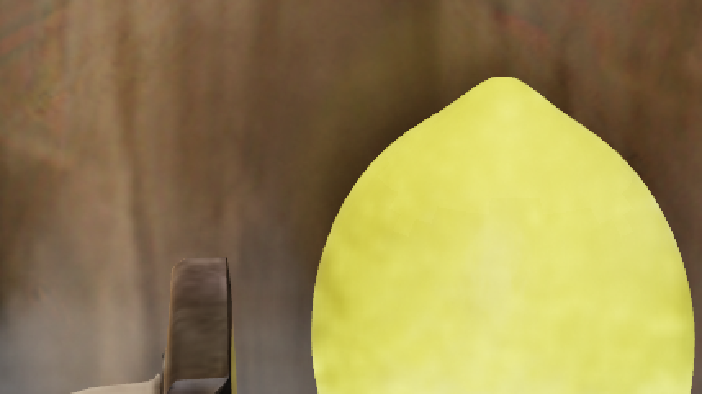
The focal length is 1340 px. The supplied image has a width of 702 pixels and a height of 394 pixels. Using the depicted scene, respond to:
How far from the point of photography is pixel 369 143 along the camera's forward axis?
185 millimetres

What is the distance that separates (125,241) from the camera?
18.6 centimetres

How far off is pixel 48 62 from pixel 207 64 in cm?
2.1

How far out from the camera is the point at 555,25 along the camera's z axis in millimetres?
182

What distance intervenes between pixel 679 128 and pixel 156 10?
7.4 cm

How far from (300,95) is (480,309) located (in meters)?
0.05

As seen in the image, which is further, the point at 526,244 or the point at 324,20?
the point at 324,20

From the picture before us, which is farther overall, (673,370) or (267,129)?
(267,129)

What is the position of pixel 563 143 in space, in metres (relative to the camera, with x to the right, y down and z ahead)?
(0.024, -0.006, 0.155)

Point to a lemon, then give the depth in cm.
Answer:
[481,316], 14.7 cm

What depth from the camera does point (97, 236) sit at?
0.19 meters

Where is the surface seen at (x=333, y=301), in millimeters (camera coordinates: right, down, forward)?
(-2, 12, 159)

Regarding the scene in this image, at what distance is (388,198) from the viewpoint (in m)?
0.15

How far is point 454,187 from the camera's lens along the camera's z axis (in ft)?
0.50

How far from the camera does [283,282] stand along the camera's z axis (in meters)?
0.19

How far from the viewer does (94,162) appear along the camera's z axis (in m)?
0.18

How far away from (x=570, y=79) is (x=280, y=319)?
0.05m
